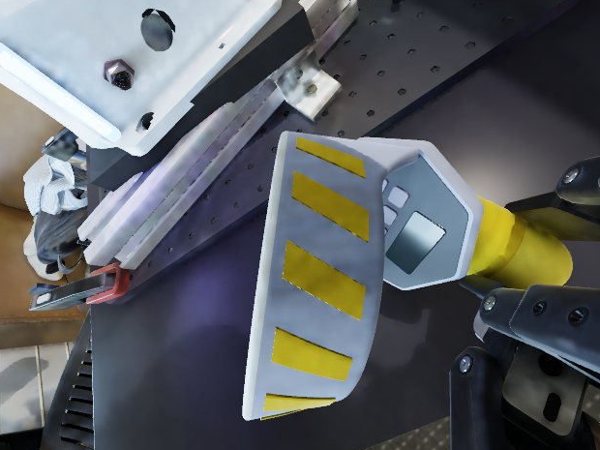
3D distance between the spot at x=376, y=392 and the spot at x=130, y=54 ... 25 centimeters
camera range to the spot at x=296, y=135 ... 7 centimeters
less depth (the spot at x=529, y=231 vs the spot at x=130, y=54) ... the spot at x=529, y=231
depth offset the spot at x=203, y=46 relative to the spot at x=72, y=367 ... -43 centimeters
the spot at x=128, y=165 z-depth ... 19 centimeters
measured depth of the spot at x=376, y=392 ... 15 centimeters
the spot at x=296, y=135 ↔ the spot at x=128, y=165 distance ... 18 centimeters
